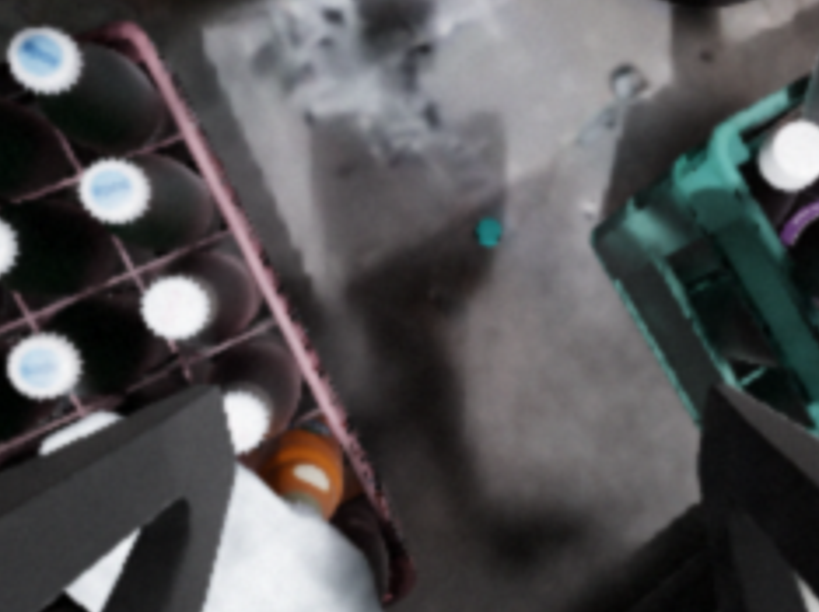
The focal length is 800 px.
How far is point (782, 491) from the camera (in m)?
0.07
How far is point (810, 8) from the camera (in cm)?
72.3
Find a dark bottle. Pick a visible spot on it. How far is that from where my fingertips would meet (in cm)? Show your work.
Where the fingertips would meet: pixel (465, 424), depth: about 10.5 cm
Dark bottle: pixel (99, 85), depth: about 39.3 cm
Forward = object depth - fingertip depth = 39.3 - 10.5 = 28.8 cm
Right of the fingertips: about -20.0 cm
Down from the fingertips: about -12.3 cm
Straight-line distance = sqrt(forward^2 + right^2 + down^2) = sqrt(28.8^2 + (-20.0)^2 + (-12.3)^2) = 37.2 cm
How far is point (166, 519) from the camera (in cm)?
9.2
